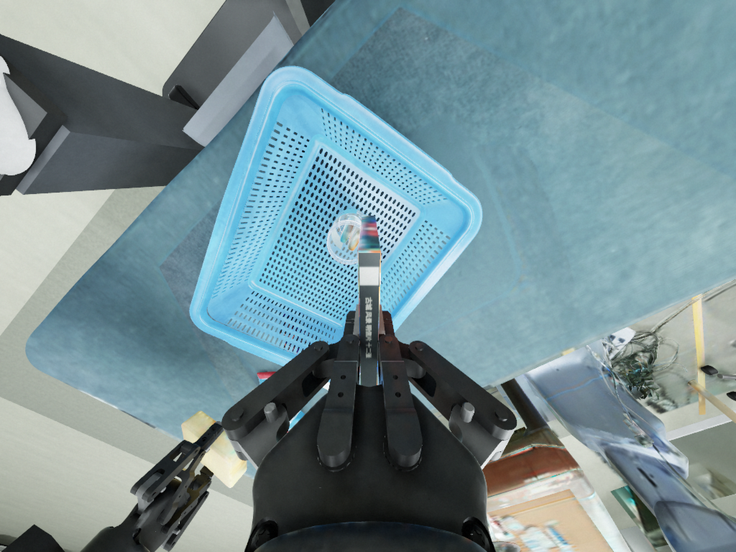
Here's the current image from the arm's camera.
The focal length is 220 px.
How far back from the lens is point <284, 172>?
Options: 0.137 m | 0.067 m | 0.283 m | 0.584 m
0.283 m
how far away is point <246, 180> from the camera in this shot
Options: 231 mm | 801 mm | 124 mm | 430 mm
231 mm
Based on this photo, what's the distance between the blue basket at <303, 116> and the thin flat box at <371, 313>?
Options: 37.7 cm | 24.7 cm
24.7 cm
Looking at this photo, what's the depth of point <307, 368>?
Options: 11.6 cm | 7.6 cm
11.6 cm
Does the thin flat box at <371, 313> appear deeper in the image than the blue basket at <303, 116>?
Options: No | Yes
No
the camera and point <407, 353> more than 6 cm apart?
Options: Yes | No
Yes
